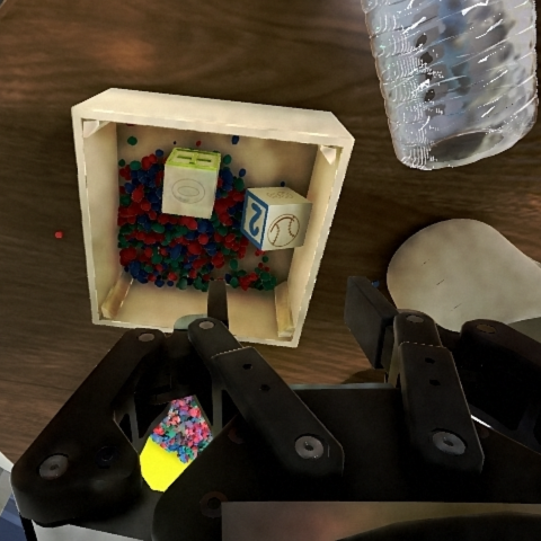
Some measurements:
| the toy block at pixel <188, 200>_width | 3.0 centimetres. |
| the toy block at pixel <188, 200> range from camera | 22.3 centimetres. |
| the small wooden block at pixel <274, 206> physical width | 4.1 centimetres. |
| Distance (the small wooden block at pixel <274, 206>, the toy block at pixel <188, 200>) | 4.8 centimetres. |
